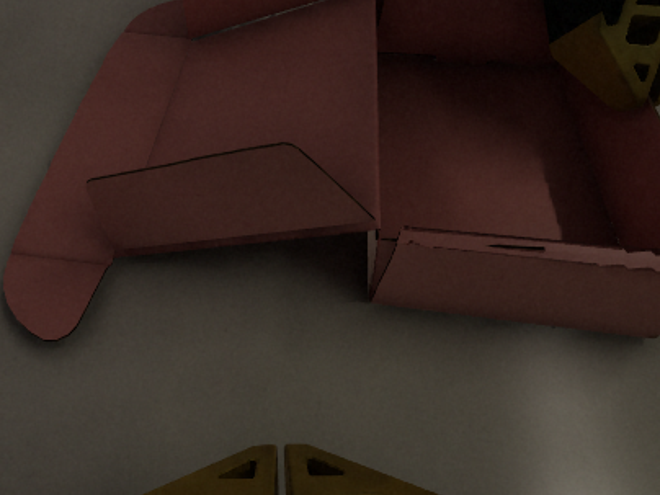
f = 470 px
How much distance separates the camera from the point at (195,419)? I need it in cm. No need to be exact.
Somewhere near 15 centimetres.
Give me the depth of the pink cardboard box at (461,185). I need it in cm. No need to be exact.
I'd say 21 centimetres.
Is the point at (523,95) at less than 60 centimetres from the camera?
yes
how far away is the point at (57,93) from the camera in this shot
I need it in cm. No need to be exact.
About 21 centimetres from the camera.
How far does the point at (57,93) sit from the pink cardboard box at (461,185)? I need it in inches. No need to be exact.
It comes to 8 inches.
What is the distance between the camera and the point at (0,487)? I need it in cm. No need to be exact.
Somewhere near 13 centimetres.
